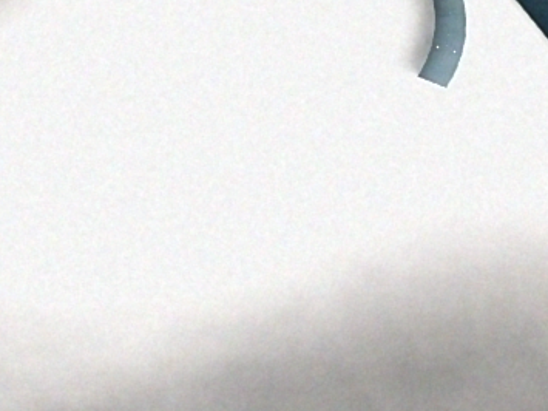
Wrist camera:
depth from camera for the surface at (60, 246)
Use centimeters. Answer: 21.4
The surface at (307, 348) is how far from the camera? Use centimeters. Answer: 22.3
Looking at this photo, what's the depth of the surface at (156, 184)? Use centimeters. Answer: 21.2
